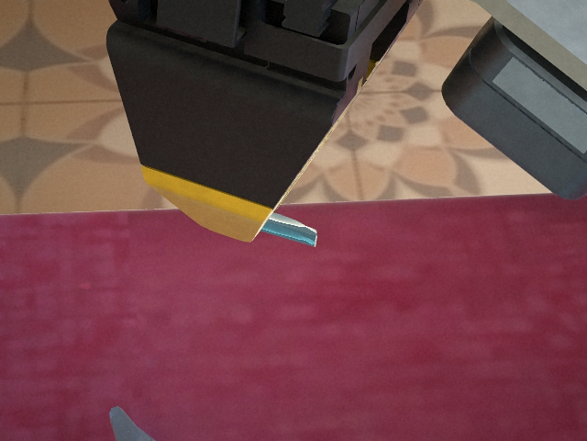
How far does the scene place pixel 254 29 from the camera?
37.3 centimetres

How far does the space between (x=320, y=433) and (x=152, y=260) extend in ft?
0.309

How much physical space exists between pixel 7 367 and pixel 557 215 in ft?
0.649

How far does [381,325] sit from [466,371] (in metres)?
0.033

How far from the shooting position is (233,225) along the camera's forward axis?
436 mm

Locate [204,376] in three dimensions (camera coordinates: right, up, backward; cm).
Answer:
(-2.8, -4.9, -52.6)

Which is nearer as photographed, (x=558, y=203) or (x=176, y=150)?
(x=176, y=150)

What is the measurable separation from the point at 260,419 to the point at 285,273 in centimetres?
6.6

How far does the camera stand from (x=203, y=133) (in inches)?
16.17

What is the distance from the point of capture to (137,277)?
55.9 centimetres

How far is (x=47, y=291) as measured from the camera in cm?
55.3

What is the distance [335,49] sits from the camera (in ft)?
1.207

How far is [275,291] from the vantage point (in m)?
0.556

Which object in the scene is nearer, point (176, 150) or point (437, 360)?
point (176, 150)

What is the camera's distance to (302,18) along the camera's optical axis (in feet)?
1.202

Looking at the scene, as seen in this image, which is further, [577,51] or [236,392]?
[236,392]

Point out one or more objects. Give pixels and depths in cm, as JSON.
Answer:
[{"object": "blue strip", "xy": [286, 229], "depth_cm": 44.9}]

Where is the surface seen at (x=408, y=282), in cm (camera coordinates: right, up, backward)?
(3.8, -2.1, -56.1)
